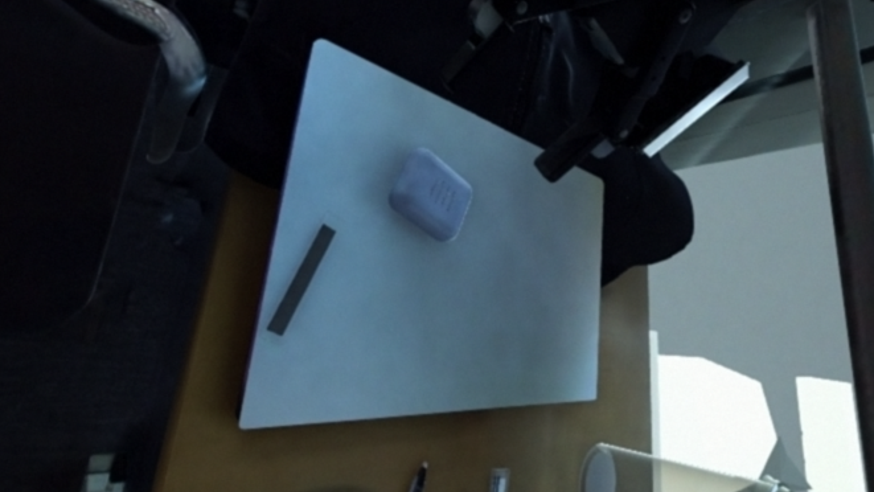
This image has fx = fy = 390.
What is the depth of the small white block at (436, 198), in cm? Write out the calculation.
True size ~ 4.9 cm
Opposite edges: (399, 172), (464, 218)
Apparent size = sqrt((464 - 399)**2 + (218 - 172)**2) = 80 px
Distance from the camera = focal length * true size / apparent size = 390 * 4.9 / 80 = 23.9 cm
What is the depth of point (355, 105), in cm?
22.4
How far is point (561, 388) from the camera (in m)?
0.31
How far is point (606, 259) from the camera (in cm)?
38.6
